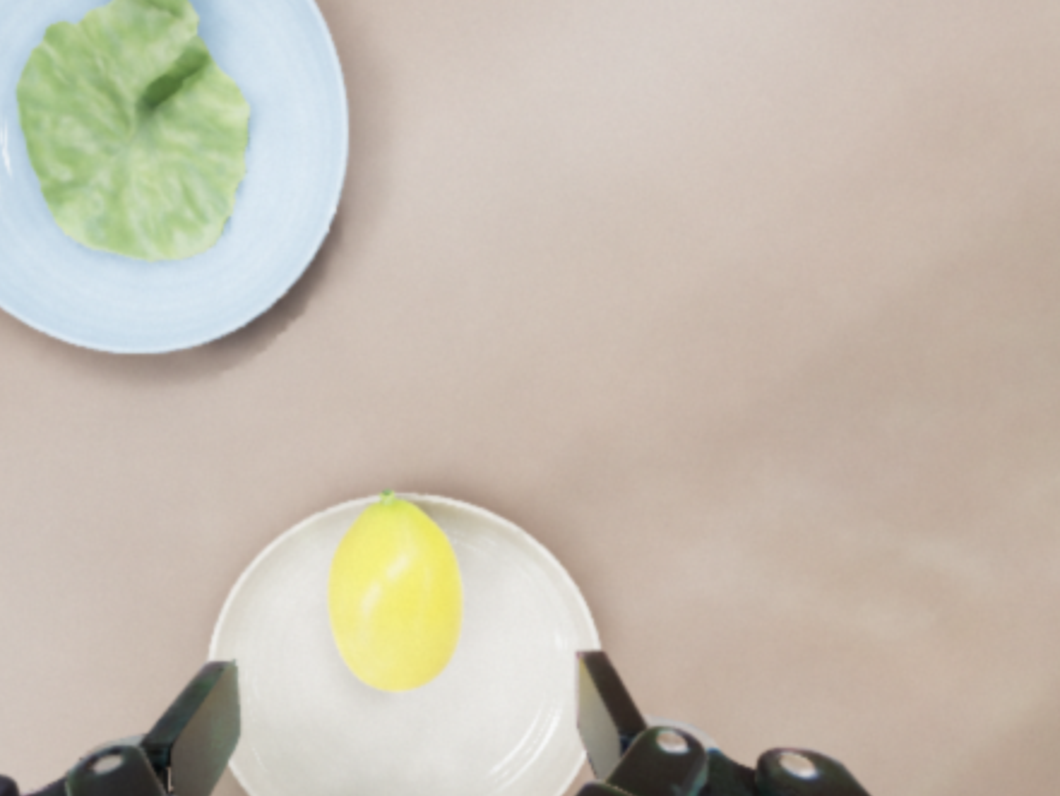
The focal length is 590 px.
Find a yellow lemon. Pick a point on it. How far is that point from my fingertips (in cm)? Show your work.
Where the fingertips would meet: at (415, 677), depth: about 16.0 cm
Yellow lemon: at (368, 583), depth: about 24.6 cm
Ahead = object depth - fingertip depth = 24.6 - 16.0 = 8.6 cm
Right of the fingertips: about -2.5 cm
Down from the fingertips: about -0.8 cm
Straight-line distance = sqrt(ahead^2 + right^2 + down^2) = sqrt(8.6^2 + (-2.5)^2 + (-0.8)^2) = 9.0 cm
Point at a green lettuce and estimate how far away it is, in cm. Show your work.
Pixel: (145, 116)
Edges: (21, 127), (201, 39)
Span in the image = sqrt((201 - 21)^2 + (127 - 39)^2) = 200 px
Actual span: about 9.5 cm
Depth = focal length * actual span / span in the image = 590 * 9.5 / 200 = 28.0 cm
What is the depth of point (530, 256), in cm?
29.5
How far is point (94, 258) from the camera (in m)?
0.287
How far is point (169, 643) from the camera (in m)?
0.320
